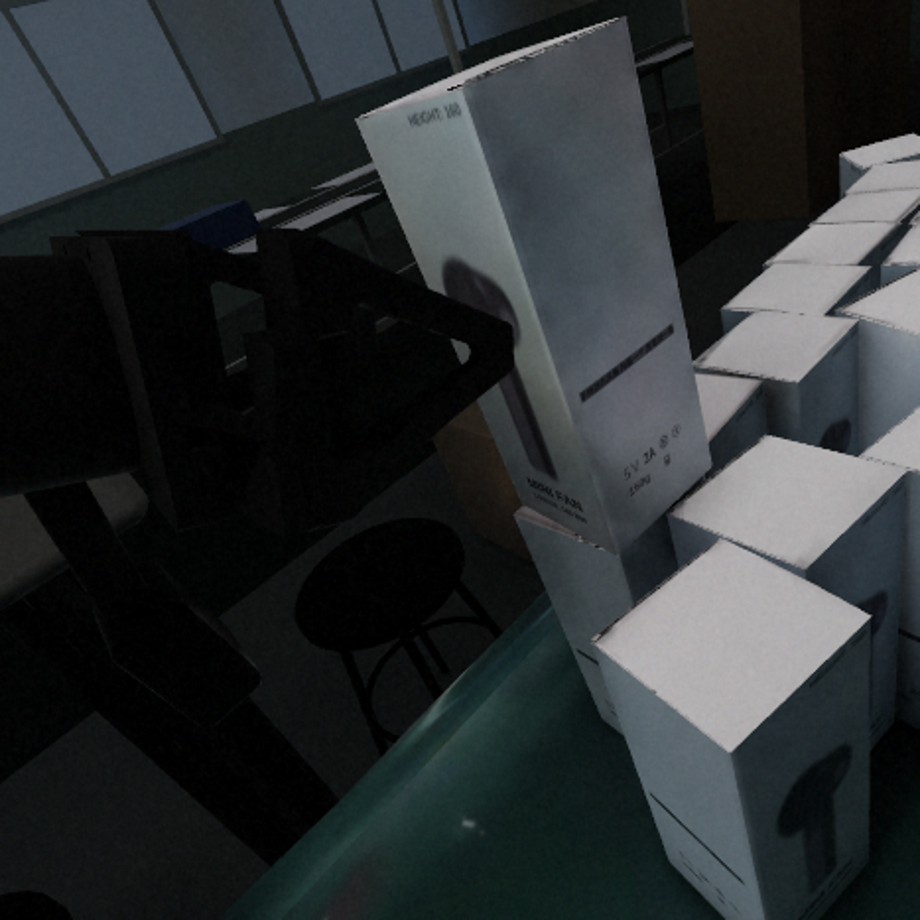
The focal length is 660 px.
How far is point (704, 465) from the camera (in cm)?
30.5
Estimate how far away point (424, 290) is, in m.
0.17
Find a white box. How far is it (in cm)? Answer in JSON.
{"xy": [580, 227], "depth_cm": 21.8}
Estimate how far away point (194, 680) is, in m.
0.20
